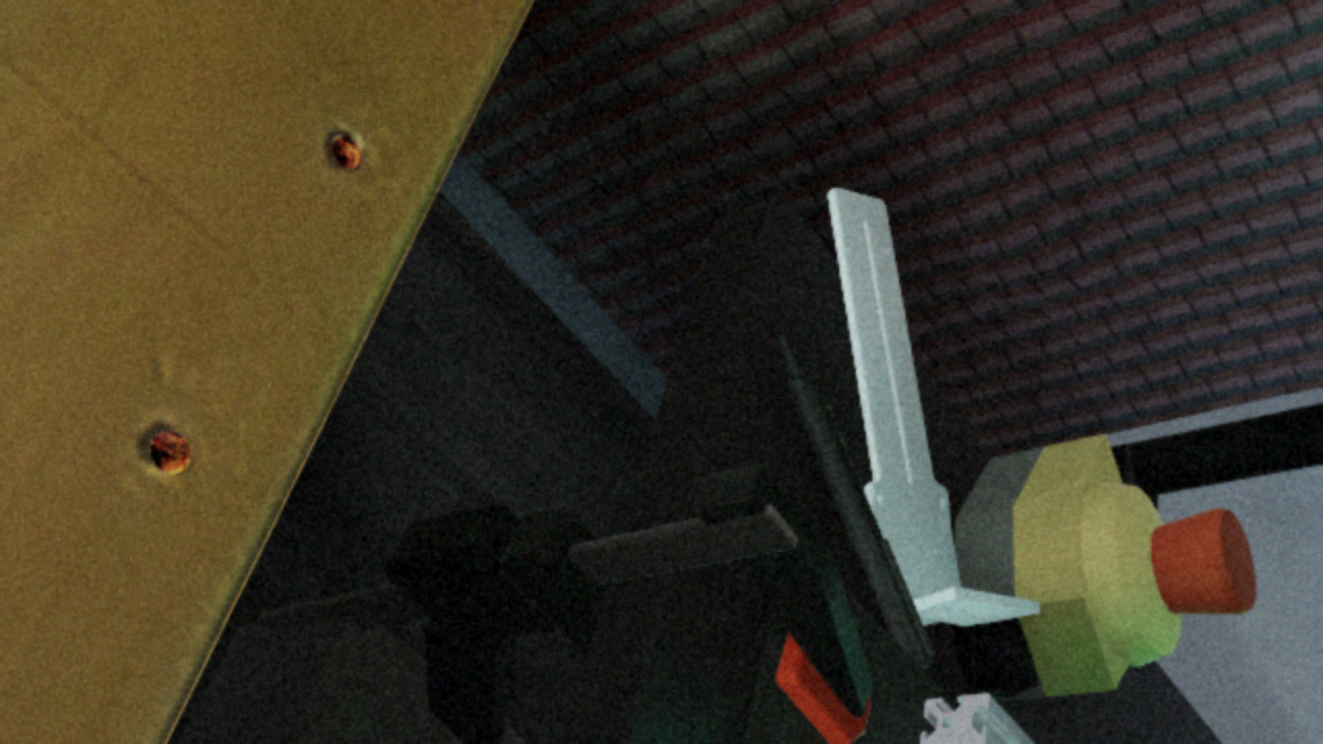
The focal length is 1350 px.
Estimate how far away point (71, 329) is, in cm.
22.5
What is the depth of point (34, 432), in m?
0.216
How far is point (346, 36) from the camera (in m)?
0.292
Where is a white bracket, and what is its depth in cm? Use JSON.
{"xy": [867, 275], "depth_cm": 52.6}
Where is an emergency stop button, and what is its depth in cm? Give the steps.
Pixel: (1007, 532)
Endpoints: (1071, 440), (1120, 681)
Apparent size = √((1120 − 1071)² + (681 − 440)²) = 246 px
Physical size ≈ 10.3 cm
Distance = focal length × physical size / apparent size = 1350 × 10.3 / 246 = 56.5 cm
